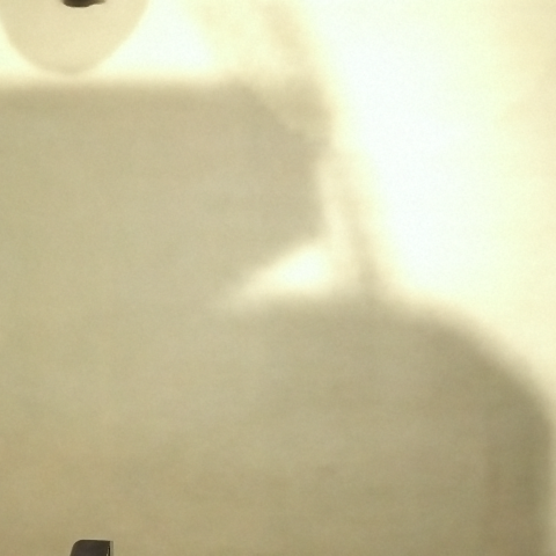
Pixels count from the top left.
To line the gripper up with pixel x=462, y=343 in its own frame, it must move 2.4 cm up.
In the gripper's forward direction, the gap from the tips to pixel x=462, y=343 measures 9.1 cm.
Pixel x=324, y=177 lies roughly 11.7 cm from the fingertips.
The side offset from the fingertips to pixel x=83, y=417 works out to 5.9 cm left.
In the photo, pixel x=462, y=343 is found to the right of the gripper.
Measured along the approach axis, the fingertips are short of pixel x=83, y=417 by 9.0 cm.
